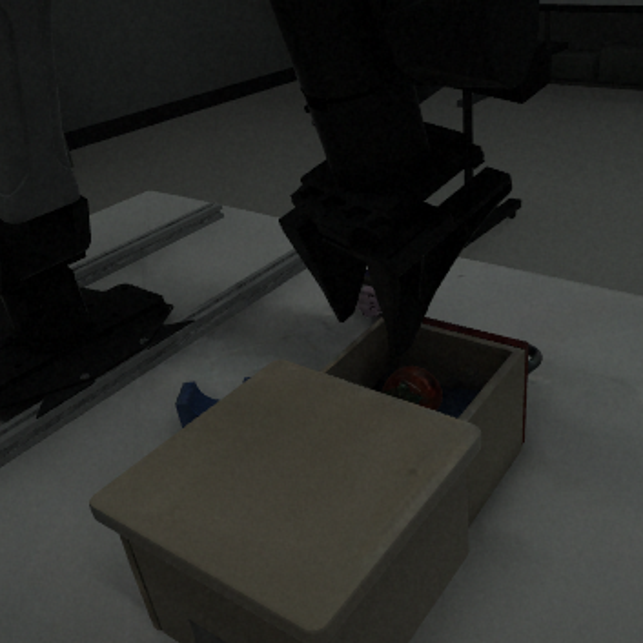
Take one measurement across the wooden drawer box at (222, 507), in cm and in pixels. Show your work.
True size ≈ 19.9 cm
Edges: (89, 507), (467, 507)
Size in the image = 467 − 89 = 378 px
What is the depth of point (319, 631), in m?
0.277
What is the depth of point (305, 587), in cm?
29.4
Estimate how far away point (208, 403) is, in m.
0.568
